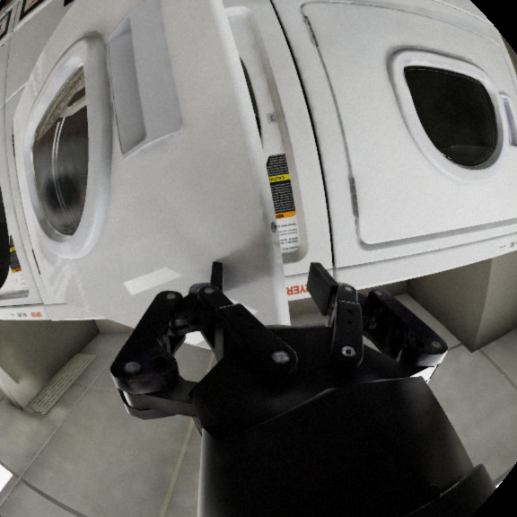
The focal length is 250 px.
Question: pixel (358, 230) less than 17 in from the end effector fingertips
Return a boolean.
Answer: True

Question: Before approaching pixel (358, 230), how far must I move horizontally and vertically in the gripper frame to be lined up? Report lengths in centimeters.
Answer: Right by 19.7 cm; down by 2.2 cm.

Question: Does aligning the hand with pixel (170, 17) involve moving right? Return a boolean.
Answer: False

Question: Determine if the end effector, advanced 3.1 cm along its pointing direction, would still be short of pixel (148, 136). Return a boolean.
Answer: False

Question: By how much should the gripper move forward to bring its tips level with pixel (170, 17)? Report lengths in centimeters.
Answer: 1.3 cm.

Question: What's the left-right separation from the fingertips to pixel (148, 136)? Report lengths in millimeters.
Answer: Left by 81 mm.

